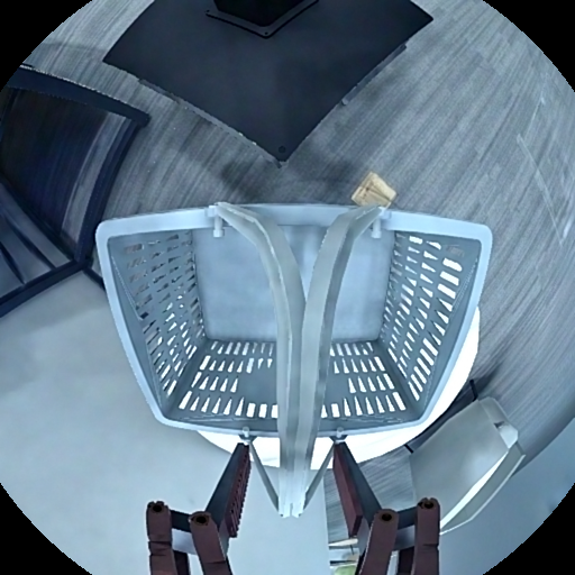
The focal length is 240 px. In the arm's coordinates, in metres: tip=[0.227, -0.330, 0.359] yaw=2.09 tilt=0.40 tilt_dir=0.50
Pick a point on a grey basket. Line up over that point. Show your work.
Grey basket: pixel (261, 265)
Going straight down, the gripper lands at: (290, 282)
Error right in the image: about -0.047 m
Error up in the image: about 0.028 m
Image right, in the arm's axes = (cos(yaw), sin(yaw)) = (cos(2.09), sin(2.09)) = (-0.496, 0.868)
Image up, in the arm's axes = (-sin(yaw), cos(yaw)) = (-0.868, -0.496)
Move = error right * image right + error up * image up = -0.047 * (-0.496, 0.868) + 0.028 * (-0.868, -0.496) = (-0.001, -0.055) m
Target = tip + move = (0.227, -0.330) + (-0.001, -0.055) = (0.226, -0.385) m
Distance to move = sqrt((-0.001)^2 + (-0.055)^2) = 0.055 m
Lined up before moving (within 0.02 m)? 0.055 >= 0.02, so no
